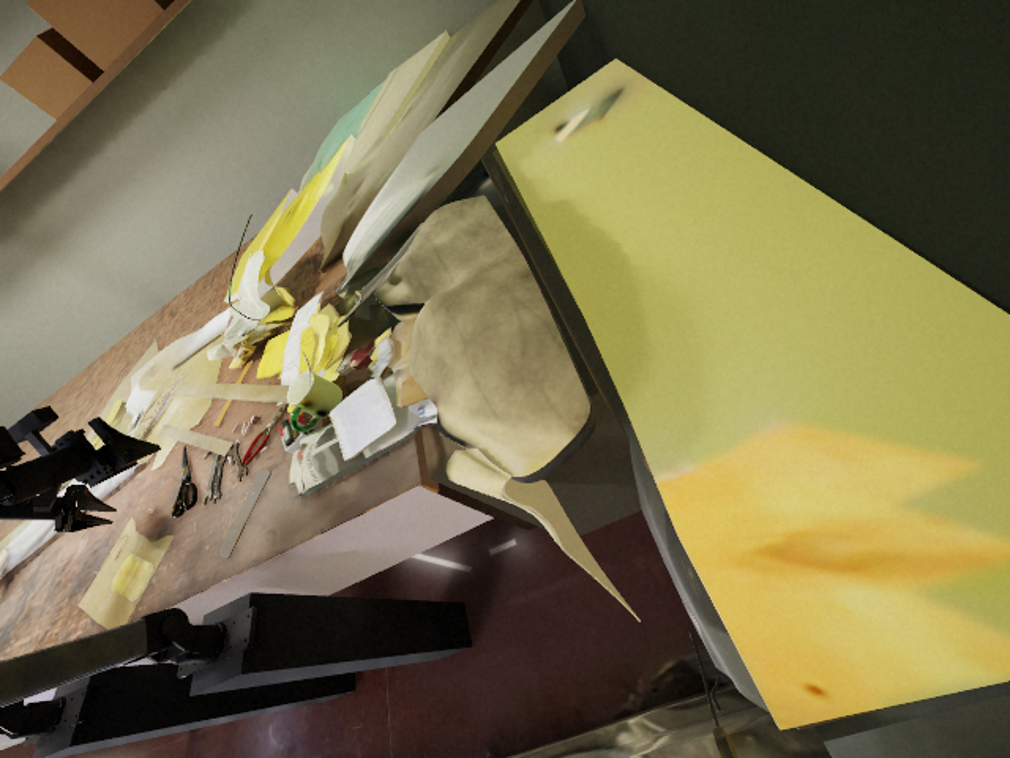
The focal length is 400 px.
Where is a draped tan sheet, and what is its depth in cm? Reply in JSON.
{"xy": [510, 414], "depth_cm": 66.5}
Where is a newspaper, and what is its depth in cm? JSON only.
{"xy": [321, 458], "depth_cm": 88.0}
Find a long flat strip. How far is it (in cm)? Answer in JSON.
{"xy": [235, 392], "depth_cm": 122.5}
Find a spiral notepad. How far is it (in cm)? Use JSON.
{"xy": [368, 425], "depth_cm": 85.4}
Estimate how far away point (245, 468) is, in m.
1.022
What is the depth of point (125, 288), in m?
2.214
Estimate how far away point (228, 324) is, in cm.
146.0
